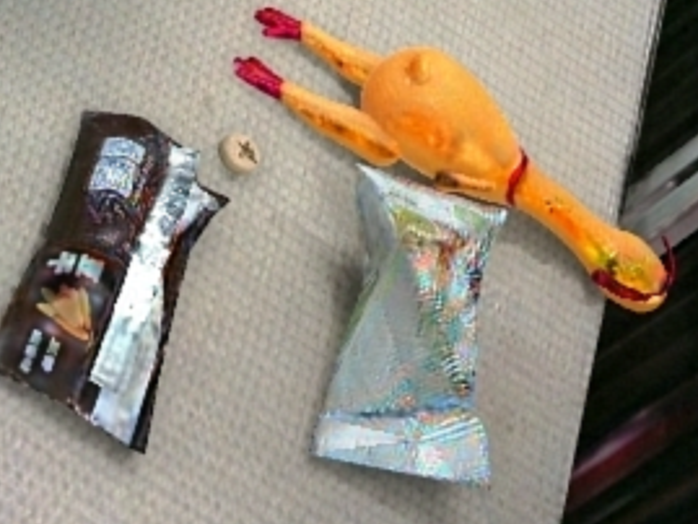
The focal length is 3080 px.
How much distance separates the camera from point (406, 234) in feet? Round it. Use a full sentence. Point (406, 234) has a depth from the camera of 6 ft.
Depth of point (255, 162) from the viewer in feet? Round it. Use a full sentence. Point (255, 162) is at a depth of 6 ft.
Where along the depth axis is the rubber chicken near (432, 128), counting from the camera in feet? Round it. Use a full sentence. The rubber chicken near (432, 128) appears at a camera distance of 6 ft.
